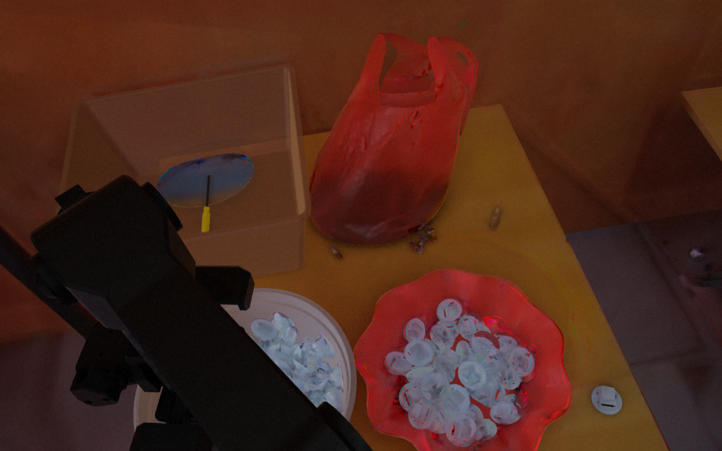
Physically, the red plastic bag seen at (378, 175) is about 28.2cm in length.
The width of the red plastic bag seen at (378, 175) is 17.0cm.
